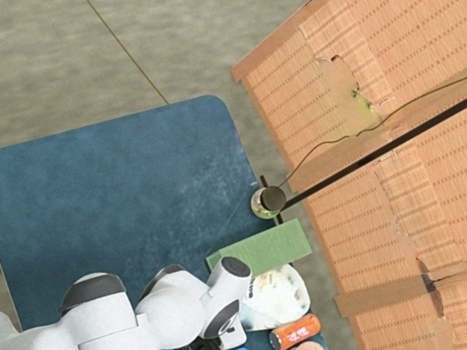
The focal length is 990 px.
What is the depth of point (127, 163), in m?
2.524
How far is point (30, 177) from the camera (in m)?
2.408
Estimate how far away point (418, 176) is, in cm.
290.1
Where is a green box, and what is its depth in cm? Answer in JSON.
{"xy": [282, 240], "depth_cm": 252.3}
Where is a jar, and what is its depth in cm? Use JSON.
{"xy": [260, 211], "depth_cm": 258.4}
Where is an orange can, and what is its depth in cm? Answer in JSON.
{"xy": [304, 327], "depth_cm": 251.5}
